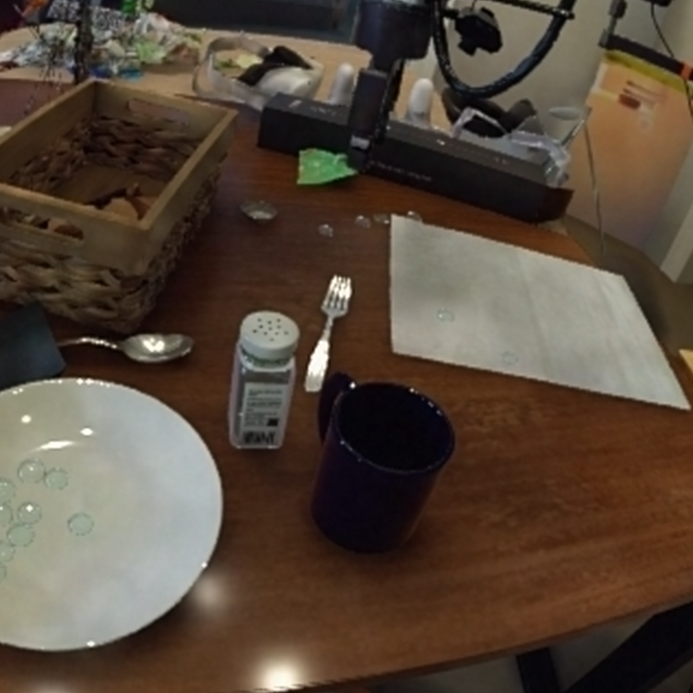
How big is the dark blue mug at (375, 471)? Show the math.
Actual size ≈ 12.0 cm
Edge pixels: (358, 552), (395, 382)
Size in pixels = √((395 - 358)² + (552 - 382)²) = 174 px
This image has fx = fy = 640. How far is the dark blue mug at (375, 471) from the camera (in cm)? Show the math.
Distance from the camera = focal length × actual size / size in pixels = 640 × 12.0 / 174 = 44.1 cm
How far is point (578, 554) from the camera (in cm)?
47.9
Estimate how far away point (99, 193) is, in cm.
69.1
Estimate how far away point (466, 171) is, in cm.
88.7
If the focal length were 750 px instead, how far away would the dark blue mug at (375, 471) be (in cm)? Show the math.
Distance from the camera = focal length × actual size / size in pixels = 750 × 12.0 / 174 = 51.7 cm
